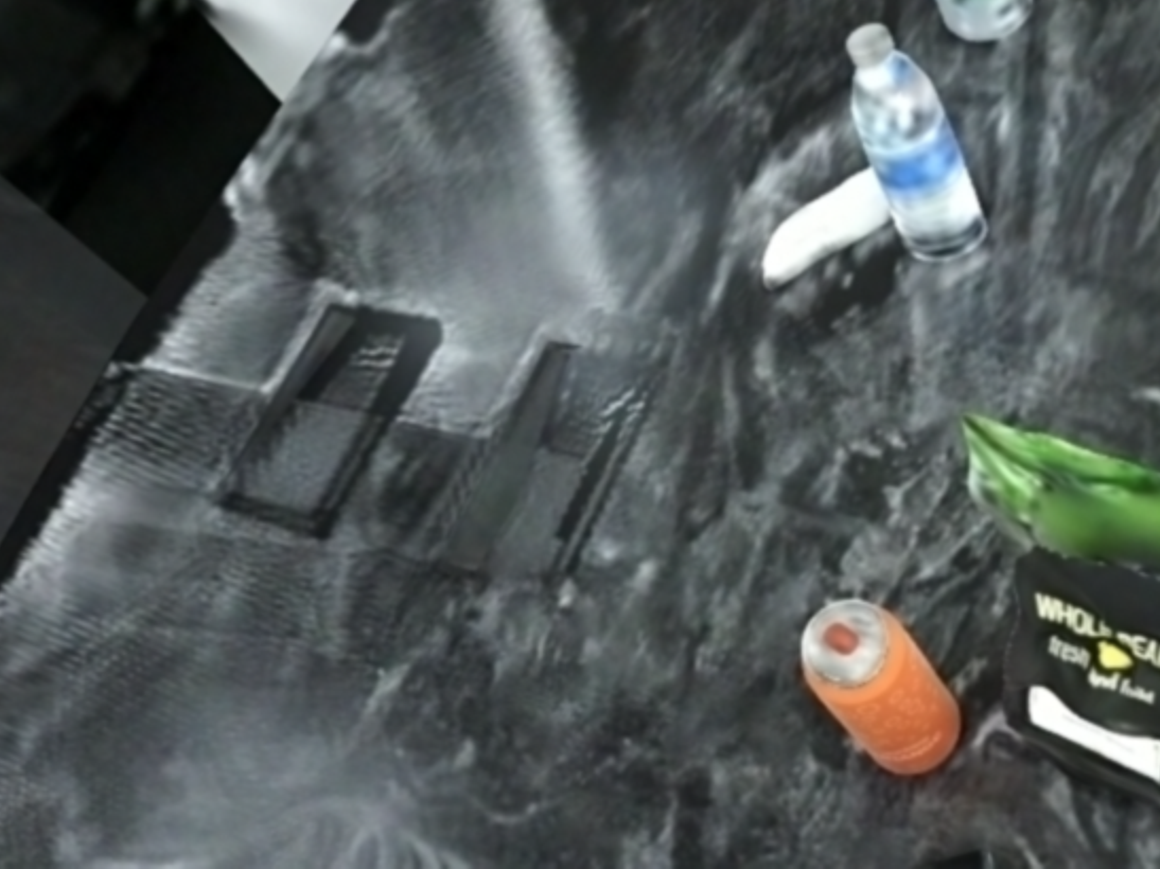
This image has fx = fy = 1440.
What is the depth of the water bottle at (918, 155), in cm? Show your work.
Real size ~ 6.6 cm
Endpoints: (874, 173), (956, 141)
Size in pixels = sqrt((956 - 874)**2 + (173 - 141)**2) = 88 px
Depth = focal length * real size / size in pixels = 1440 * 6.6 / 88 = 108.0 cm
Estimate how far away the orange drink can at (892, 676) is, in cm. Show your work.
Real size ~ 6.5 cm
Endpoints: (838, 720), (922, 653)
Size in pixels = sqrt((922 - 838)**2 + (720 - 653)**2) = 107 px
Depth = focal length * real size / size in pixels = 1440 * 6.5 / 107 = 87.5 cm
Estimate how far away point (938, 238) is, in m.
1.132
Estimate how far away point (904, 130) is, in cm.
104.6
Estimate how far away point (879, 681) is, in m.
0.831
